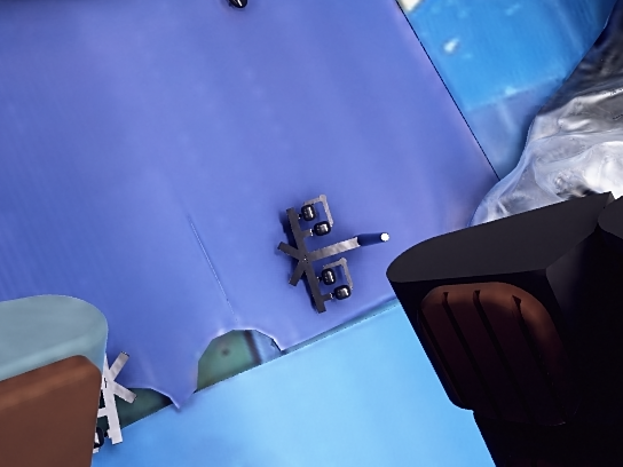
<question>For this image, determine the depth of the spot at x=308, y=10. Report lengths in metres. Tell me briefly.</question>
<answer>Depth: 0.30m.</answer>
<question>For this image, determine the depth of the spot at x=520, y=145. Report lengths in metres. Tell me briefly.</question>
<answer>Depth: 0.32m.</answer>
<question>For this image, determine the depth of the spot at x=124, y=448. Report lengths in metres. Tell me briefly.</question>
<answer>Depth: 0.24m.</answer>
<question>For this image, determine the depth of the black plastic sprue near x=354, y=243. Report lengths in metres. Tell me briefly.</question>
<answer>Depth: 0.27m.</answer>
